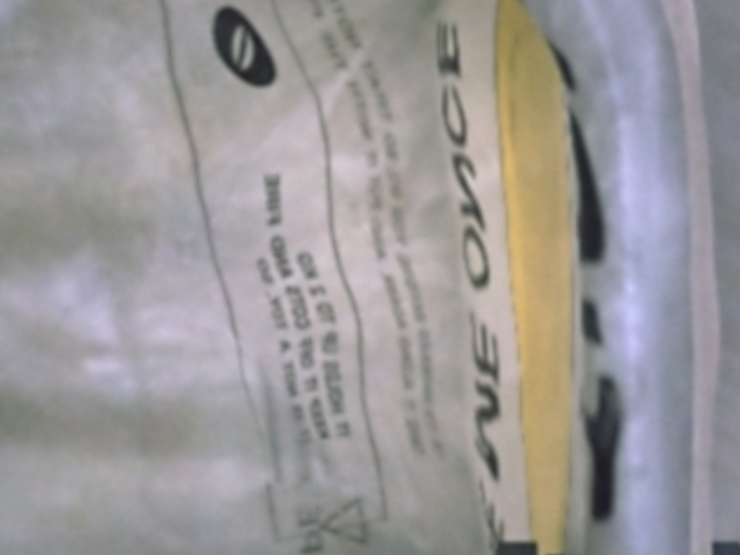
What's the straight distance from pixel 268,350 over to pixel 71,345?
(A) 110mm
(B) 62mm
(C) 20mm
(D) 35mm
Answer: (D) 35mm
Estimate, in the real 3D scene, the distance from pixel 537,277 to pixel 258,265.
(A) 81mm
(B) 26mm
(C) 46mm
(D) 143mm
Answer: (A) 81mm
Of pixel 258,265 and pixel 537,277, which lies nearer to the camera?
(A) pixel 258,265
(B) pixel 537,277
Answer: (B) pixel 537,277
